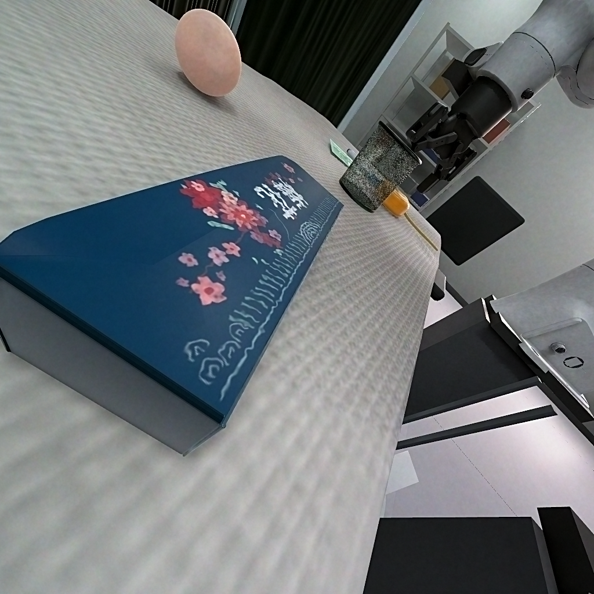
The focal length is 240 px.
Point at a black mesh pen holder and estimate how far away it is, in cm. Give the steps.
Pixel: (346, 188)
Edge pixels: (359, 152), (396, 188)
Size in the image = √((396 - 359)² + (188 - 152)²) = 52 px
Physical size ≈ 8.1 cm
Depth = focal length · physical size / size in the image = 240 · 8.1 / 52 = 37.4 cm
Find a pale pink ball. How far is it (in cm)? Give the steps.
Pixel: (216, 44)
Edge pixels: (180, 66), (235, 38)
Size in the image = √((235 - 180)² + (66 - 38)²) = 62 px
Physical size ≈ 5.9 cm
Depth = focal length · physical size / size in the image = 240 · 5.9 / 62 = 22.8 cm
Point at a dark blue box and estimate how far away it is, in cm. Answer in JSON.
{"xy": [154, 310], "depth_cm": 4.9}
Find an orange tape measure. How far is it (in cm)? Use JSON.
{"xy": [397, 200], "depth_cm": 45.6}
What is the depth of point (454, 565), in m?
0.158
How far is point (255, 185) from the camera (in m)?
0.110
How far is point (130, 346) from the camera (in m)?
0.043
